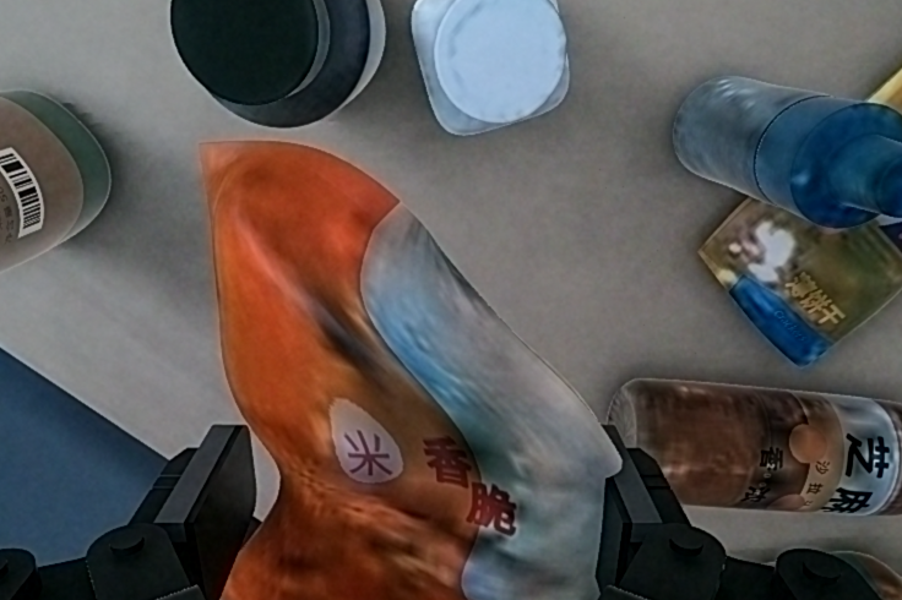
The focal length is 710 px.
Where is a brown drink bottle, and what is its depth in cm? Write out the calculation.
Position in the image: (793, 472)
Edge pixels: (781, 511), (790, 390)
Span in pixels = sqrt((790 - 781)^2 + (511 - 390)^2) = 121 px
Actual span ≈ 5.8 cm
Distance = focal length * actual span / span in pixels = 710 * 5.8 / 121 = 34.0 cm
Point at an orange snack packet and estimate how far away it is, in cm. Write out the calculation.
Position in the image: (414, 393)
Edge pixels: (242, 416), (583, 400)
Span in pixels = sqrt((583 - 242)^2 + (416 - 400)^2) = 341 px
Actual span ≈ 6.5 cm
Distance = focal length * actual span / span in pixels = 710 * 6.5 / 341 = 13.5 cm
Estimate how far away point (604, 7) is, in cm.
29.8
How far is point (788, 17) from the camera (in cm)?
30.0
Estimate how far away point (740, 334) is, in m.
0.36
